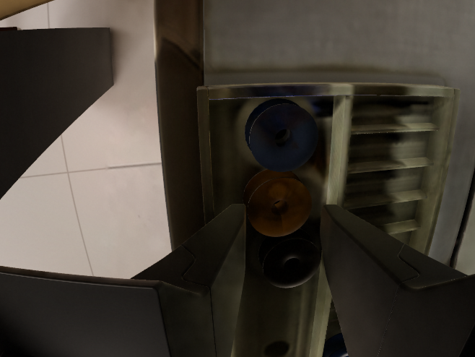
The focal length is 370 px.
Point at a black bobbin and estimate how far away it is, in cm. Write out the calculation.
Location: (297, 263)
Edge pixels: (261, 265), (318, 252)
Size in the image = sqrt((318 - 261)**2 + (265 - 252)**2) = 58 px
True size ~ 2.1 cm
Distance = focal length * true size / size in the image = 370 * 2.1 / 58 = 13.4 cm
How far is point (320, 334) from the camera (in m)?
0.145
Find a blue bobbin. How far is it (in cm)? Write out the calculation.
Location: (255, 135)
Edge pixels: (254, 108), (306, 161)
Size in the image = sqrt((306 - 254)**2 + (161 - 108)**2) = 74 px
True size ~ 2.3 cm
Distance = focal length * true size / size in the image = 370 * 2.3 / 74 = 11.5 cm
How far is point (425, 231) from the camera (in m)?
0.135
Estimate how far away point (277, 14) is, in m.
0.105
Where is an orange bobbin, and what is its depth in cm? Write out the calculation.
Location: (291, 209)
Edge pixels: (261, 171), (292, 232)
Size in the image = sqrt((292 - 261)**2 + (232 - 171)**2) = 68 px
True size ~ 2.3 cm
Distance = focal length * true size / size in the image = 370 * 2.3 / 68 = 12.5 cm
